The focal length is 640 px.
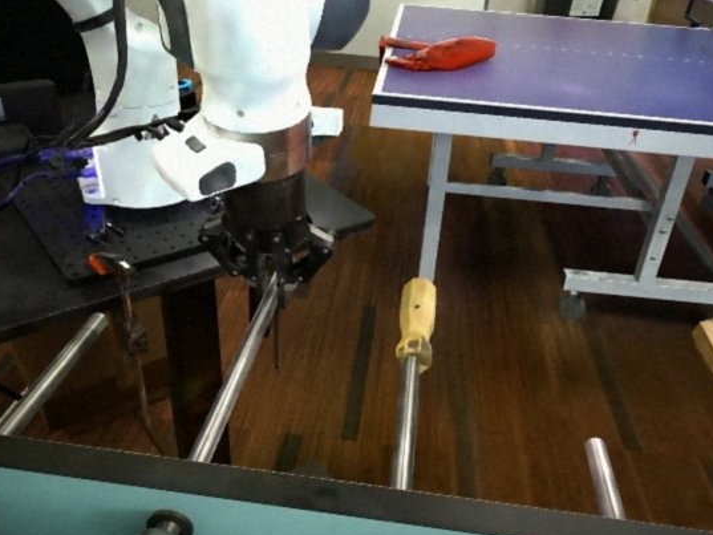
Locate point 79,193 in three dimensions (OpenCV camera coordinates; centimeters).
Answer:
(-43.6, -11.7, 101.4)

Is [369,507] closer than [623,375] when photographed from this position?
Yes

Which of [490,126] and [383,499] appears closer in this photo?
[383,499]

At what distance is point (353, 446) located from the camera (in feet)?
5.21

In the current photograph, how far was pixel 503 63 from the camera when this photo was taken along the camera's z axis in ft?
6.32

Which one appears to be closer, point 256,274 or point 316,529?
point 316,529

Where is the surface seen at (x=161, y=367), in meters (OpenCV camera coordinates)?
(-0.435, 0.222, 1.445)

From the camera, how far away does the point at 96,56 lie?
0.83 metres

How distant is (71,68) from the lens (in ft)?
4.77

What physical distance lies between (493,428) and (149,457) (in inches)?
53.61

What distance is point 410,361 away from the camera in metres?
0.57

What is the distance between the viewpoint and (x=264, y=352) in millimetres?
1882

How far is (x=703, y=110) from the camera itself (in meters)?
1.59

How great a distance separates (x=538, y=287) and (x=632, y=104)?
83.1cm

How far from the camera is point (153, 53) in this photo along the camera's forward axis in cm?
83.2

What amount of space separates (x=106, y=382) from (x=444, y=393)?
2.862ft

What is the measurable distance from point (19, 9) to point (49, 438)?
0.97 m

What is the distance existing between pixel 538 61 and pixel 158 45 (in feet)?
4.74

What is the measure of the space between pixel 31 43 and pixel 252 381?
0.98 metres

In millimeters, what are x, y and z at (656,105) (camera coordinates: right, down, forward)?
(760, -410, 1605)

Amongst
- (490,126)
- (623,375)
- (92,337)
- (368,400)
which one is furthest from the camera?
(623,375)

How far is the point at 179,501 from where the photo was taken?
41.5 cm

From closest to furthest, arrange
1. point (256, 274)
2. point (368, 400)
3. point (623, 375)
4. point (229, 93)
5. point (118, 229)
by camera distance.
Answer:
point (229, 93) < point (256, 274) < point (118, 229) < point (368, 400) < point (623, 375)
